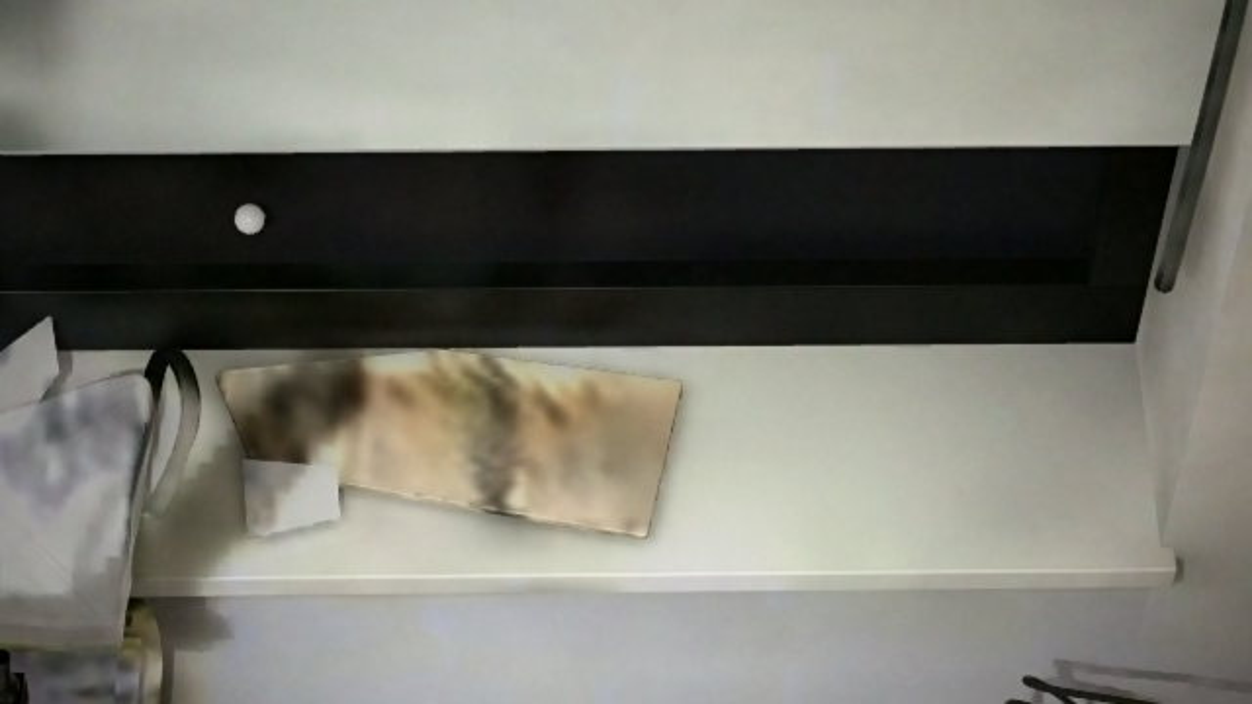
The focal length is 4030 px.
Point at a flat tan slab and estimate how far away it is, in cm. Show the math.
Location: (319, 419)
Edge pixels: (242, 444), (668, 444)
Apparent size = 668 - 242 = 426 px
Actual size: about 24.6 cm
Distance from the camera = focal length * actual size / apparent size = 4030 * 24.6 / 426 = 232.7 cm
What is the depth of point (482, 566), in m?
2.289
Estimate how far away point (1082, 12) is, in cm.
208.2
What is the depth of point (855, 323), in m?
2.364
